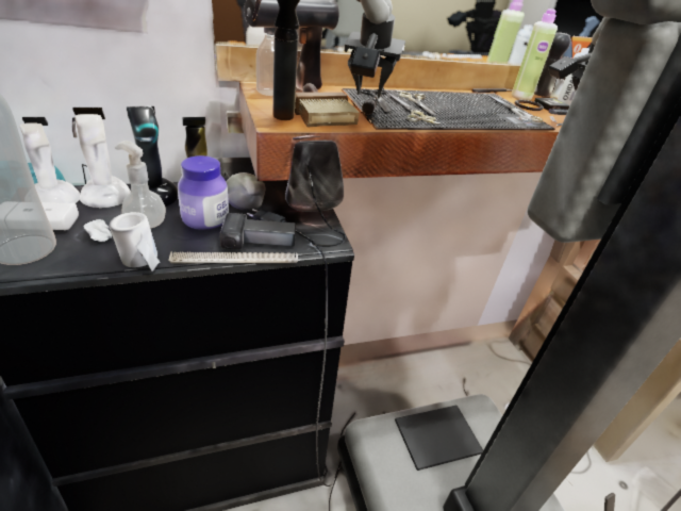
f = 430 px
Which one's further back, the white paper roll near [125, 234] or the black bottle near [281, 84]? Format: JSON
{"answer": "black bottle"}

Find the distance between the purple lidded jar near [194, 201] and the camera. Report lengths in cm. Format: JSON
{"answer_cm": 76.2}

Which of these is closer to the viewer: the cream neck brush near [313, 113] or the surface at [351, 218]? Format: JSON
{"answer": "cream neck brush near [313, 113]"}

